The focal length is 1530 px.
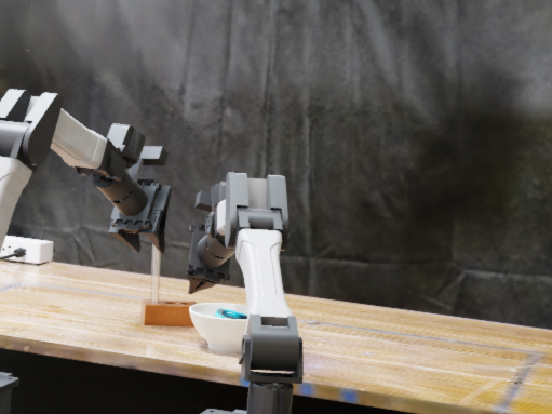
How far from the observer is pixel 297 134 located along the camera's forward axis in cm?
317.9

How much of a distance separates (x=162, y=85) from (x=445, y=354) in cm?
91.3

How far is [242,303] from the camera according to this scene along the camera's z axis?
120.22 inches

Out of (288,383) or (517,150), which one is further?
(517,150)

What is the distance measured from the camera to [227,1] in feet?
10.523

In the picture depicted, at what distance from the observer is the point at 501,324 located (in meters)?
3.056

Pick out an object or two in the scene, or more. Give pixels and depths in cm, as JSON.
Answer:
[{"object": "white power strip box", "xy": [43, 254], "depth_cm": 330.2}, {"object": "orange brown block", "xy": [161, 310], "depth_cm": 276.0}]

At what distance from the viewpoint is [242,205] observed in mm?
2339

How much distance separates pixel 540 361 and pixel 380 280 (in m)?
0.510

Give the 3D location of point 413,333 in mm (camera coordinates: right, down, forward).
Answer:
(259, 239, 2893)

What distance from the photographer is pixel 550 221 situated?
307.7cm

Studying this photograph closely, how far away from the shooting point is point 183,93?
10.641 ft

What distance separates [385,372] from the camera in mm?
2543

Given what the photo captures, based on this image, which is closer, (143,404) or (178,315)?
(178,315)

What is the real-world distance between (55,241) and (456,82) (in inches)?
37.24

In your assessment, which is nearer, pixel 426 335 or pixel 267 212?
pixel 267 212

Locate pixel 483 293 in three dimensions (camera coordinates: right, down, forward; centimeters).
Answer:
(42.1, 17.5, 311.5)

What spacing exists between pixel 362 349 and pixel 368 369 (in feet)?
0.498
